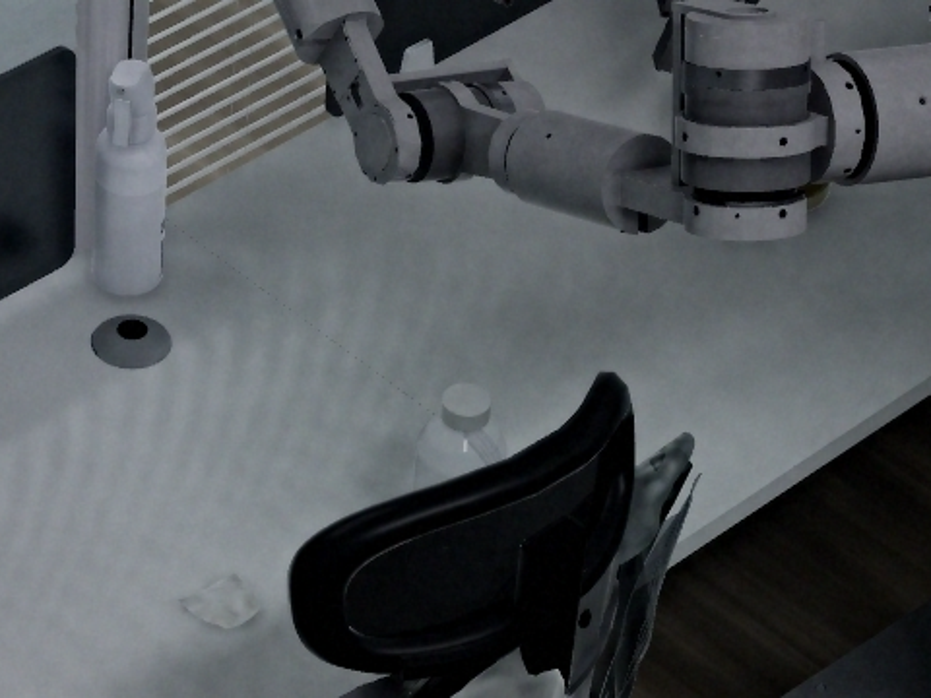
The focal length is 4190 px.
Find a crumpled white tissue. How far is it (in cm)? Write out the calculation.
Pixel: (214, 607)
Opposite edges: (198, 617), (251, 591)
Size in the image = √((251 - 198)² + (617 - 591)²) = 59 px
True size ≈ 4.8 cm
Distance from the camera = focal length · true size / size in the image = 4190 · 4.8 / 59 = 340.9 cm
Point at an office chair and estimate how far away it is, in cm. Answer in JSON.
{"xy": [542, 532], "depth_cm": 294.6}
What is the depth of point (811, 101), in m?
2.892
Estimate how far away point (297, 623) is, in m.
2.938
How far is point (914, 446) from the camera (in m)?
4.711
